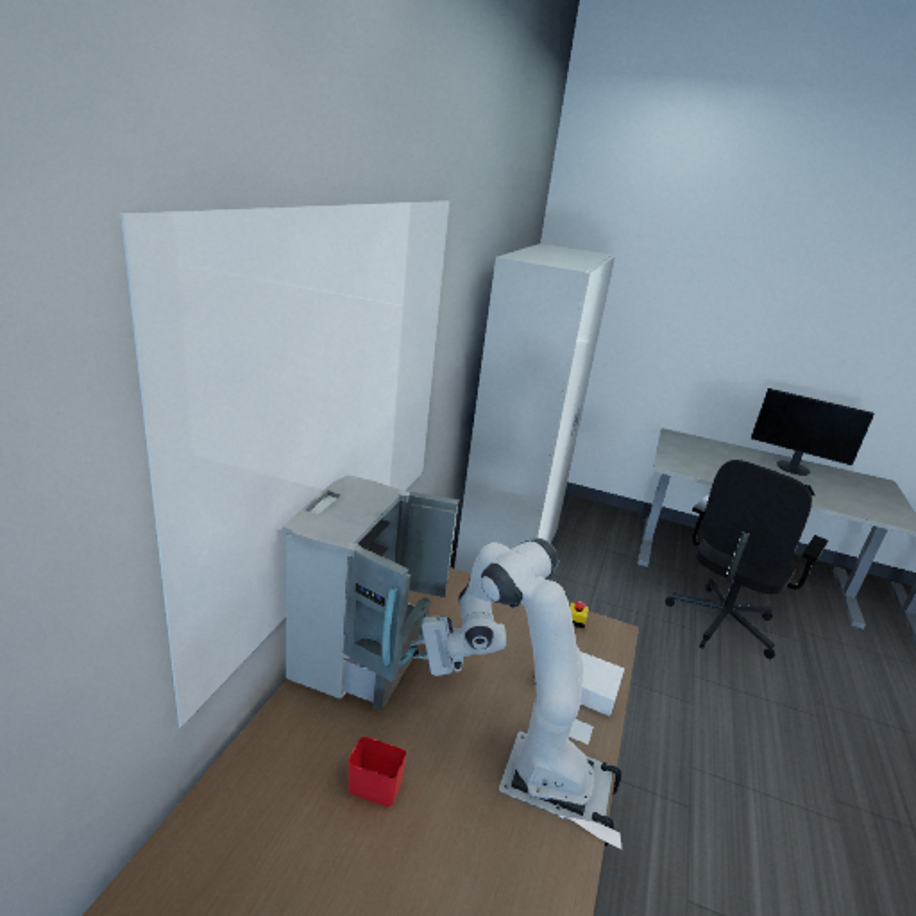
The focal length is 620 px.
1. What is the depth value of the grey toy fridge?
Roughly 2.03 meters from the viewpoint.
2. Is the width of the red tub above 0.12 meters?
Yes
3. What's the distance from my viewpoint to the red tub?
Close to 1.60 meters.
